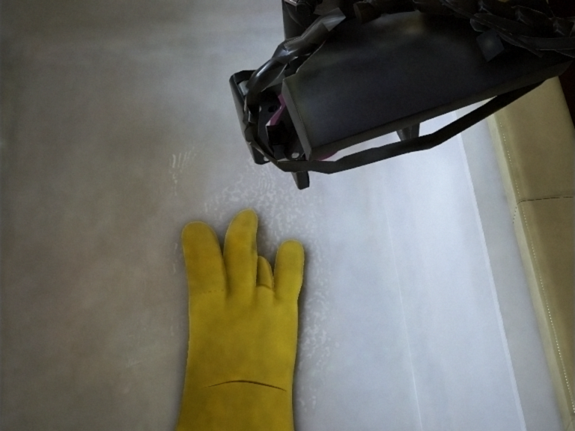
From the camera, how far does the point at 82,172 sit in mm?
870

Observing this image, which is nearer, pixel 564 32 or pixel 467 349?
pixel 564 32

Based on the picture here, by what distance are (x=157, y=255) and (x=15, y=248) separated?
12.9 cm

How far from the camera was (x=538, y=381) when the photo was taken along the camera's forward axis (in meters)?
0.598

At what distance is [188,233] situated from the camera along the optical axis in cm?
80.9

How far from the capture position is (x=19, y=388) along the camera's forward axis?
75.9 cm

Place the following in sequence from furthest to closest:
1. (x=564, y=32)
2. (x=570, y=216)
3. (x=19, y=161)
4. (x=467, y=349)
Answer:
(x=19, y=161)
(x=467, y=349)
(x=570, y=216)
(x=564, y=32)

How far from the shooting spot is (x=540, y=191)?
0.638 m

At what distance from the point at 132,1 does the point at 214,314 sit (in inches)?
13.49

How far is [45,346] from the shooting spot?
0.779 metres

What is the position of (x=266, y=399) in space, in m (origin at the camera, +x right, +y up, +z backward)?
(-0.016, -0.147, -0.734)

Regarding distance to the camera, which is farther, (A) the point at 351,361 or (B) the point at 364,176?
(B) the point at 364,176

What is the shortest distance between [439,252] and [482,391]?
135 millimetres

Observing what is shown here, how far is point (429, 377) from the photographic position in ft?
2.463

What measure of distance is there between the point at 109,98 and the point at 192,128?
0.301ft

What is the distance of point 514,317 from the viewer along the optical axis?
0.622m

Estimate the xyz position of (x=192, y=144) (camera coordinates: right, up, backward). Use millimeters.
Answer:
(-91, 69, -887)
